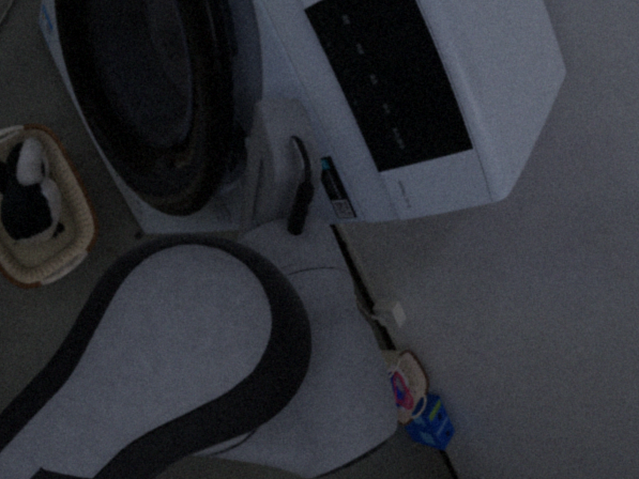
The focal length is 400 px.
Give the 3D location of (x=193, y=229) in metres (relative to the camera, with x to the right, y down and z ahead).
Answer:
(-0.216, -0.016, 0.656)

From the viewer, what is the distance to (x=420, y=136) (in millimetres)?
300

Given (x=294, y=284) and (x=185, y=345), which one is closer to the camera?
(x=185, y=345)

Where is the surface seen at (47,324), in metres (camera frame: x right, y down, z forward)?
(-0.617, 0.200, 0.744)

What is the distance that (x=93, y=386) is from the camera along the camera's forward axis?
0.407ft

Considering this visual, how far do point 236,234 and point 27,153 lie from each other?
1.994 feet

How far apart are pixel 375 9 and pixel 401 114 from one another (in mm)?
86

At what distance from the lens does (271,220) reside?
0.291 meters

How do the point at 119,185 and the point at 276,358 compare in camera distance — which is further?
the point at 119,185

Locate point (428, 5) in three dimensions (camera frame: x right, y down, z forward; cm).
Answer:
(7.8, -16.6, 24.0)

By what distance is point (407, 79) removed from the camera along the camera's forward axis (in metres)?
0.278

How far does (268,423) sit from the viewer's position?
22.8 centimetres

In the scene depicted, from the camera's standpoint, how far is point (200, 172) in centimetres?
41.3

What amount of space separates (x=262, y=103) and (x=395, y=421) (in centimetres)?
23.8

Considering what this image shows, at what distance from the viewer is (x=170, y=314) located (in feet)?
0.452

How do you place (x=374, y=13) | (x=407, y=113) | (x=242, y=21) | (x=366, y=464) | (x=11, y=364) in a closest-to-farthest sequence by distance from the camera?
(x=374, y=13), (x=407, y=113), (x=242, y=21), (x=11, y=364), (x=366, y=464)

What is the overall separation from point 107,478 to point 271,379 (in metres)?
0.075

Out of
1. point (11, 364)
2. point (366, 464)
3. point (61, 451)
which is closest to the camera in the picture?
point (61, 451)

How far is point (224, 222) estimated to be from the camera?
1.853ft

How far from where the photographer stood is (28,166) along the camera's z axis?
61.3cm

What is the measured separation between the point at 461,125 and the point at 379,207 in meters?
0.113

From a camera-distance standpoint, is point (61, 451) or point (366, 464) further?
point (366, 464)

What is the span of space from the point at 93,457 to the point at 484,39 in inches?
14.87
